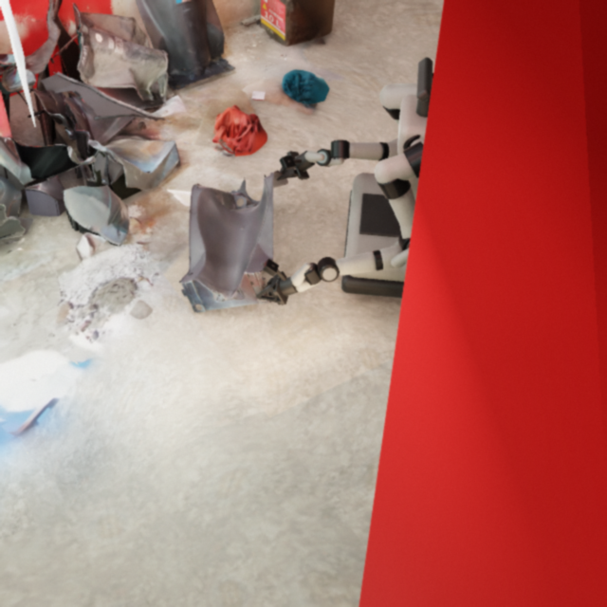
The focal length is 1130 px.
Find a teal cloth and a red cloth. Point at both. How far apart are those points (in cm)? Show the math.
Teal cloth: at (307, 92), depth ≈ 453.4 cm
Red cloth: at (246, 132), depth ≈ 427.8 cm
Offset in the image plane ≈ 30.8 cm
Depth offset = 453.4 - 427.8 = 25.6 cm
Total distance = √(offset in the image plane² + depth offset²) = √(30.8² + 25.6²) = 40.0 cm
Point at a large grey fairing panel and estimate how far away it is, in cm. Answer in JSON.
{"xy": [227, 226], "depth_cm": 390.5}
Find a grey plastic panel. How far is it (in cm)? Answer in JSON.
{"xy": [128, 48], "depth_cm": 431.7}
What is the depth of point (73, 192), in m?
3.93
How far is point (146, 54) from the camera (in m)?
4.37
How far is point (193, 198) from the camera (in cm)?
389.5
